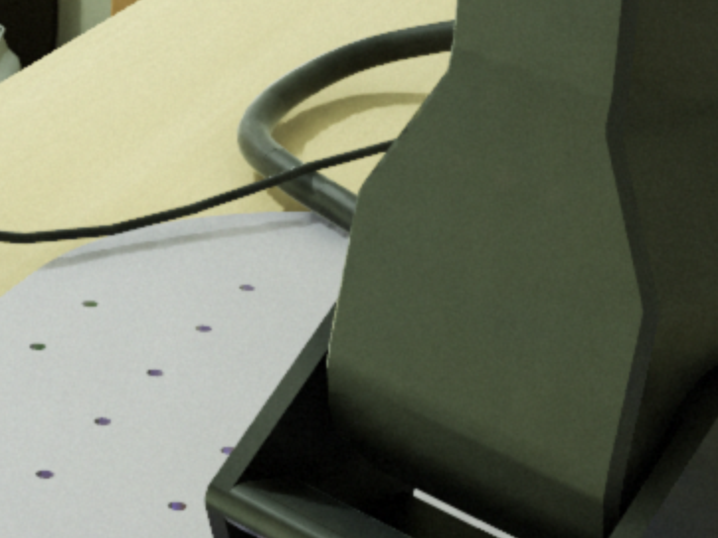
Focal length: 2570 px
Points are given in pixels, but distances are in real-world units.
Q1. What's the spatial distance between the spot at x=293, y=442 and the spot at x=503, y=208?
A1. Around 6.8 cm, point to point.

Q2. What is the distance between the camera and the spot at x=293, y=382?
A2. Looks like 47.8 cm.

Q3. Could you estimate how far the spot at x=503, y=208 is from the camera?
A3. Estimated at 44.3 cm.

Q4. How far does the spot at x=293, y=442 lie from the point of view of this shot?
A4. Approximately 48.0 cm.

Q5. So how far away from us is the spot at x=626, y=378 in this picture?
A5. Approximately 42.9 cm.

